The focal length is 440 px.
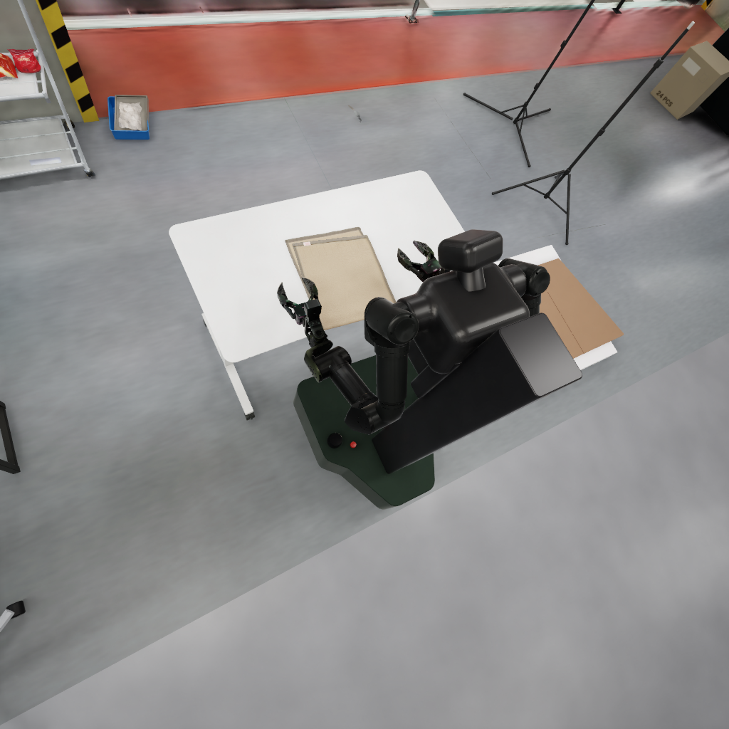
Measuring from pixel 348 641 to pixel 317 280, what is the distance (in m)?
1.58

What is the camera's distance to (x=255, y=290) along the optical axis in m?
1.61

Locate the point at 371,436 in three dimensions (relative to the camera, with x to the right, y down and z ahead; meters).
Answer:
(0.034, 0.332, 2.005)

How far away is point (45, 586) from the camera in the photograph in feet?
5.79

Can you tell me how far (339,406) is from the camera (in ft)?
6.63

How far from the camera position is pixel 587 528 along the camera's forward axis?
2.43m

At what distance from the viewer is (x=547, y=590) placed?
2243 millimetres

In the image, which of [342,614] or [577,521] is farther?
[577,521]

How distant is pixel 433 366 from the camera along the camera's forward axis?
3.924ft

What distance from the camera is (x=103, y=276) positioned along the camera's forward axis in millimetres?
2323

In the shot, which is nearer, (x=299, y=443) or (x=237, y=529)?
(x=237, y=529)

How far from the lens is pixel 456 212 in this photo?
3127 mm

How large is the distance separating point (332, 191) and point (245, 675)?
207.0 cm

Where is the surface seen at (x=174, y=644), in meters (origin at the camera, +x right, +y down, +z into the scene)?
(-0.783, 1.151, 1.794)

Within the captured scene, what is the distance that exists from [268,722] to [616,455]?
2.31 m

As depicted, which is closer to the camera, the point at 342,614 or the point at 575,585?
the point at 342,614

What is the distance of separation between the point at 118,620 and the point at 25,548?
485mm
